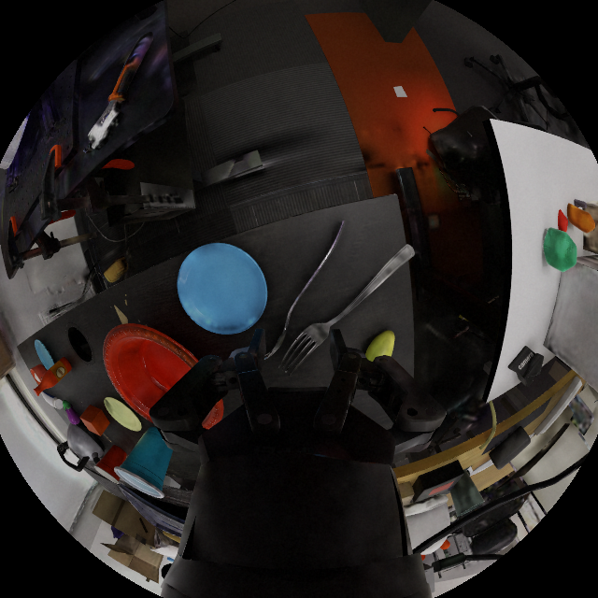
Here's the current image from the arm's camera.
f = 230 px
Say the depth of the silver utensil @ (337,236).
Its depth is about 19.4cm.
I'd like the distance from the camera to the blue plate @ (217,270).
Close to 21.8cm.
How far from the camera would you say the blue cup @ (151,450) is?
Close to 27.4cm.
